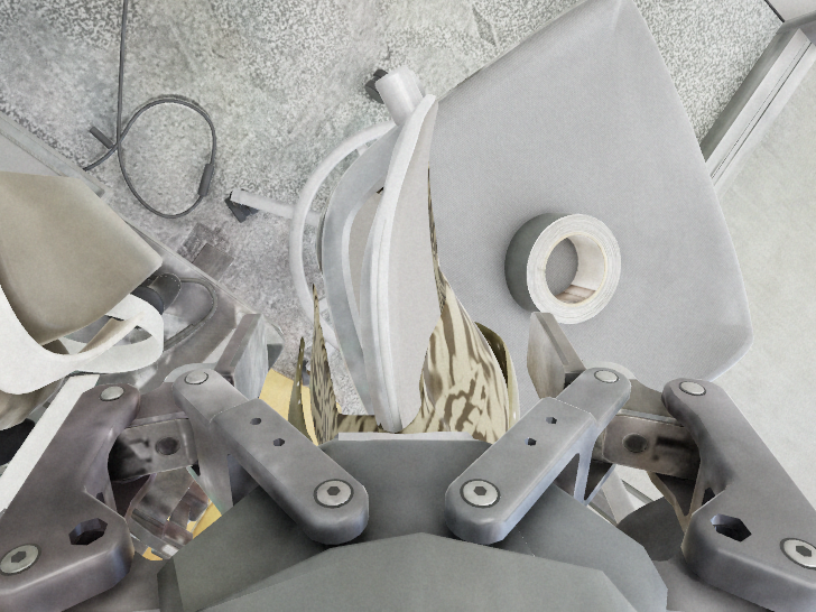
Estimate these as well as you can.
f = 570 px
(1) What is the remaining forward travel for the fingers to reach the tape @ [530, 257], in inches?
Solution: 15.6 in.
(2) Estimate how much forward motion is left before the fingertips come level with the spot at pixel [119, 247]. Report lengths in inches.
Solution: 7.7 in.
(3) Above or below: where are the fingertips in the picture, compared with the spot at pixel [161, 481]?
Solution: Above.
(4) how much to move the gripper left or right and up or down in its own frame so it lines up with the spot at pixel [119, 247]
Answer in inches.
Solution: Left 7.4 in, down 1.6 in.
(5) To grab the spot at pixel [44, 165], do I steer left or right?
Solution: Left.
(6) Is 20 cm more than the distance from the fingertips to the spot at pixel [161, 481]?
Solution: No.
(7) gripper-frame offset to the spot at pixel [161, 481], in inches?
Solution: Left 8.1 in, down 10.8 in, forward 9.0 in.
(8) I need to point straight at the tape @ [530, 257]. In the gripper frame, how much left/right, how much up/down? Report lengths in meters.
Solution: Right 0.151 m, down 0.120 m.
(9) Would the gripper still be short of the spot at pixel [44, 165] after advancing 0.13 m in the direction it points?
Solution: Yes.
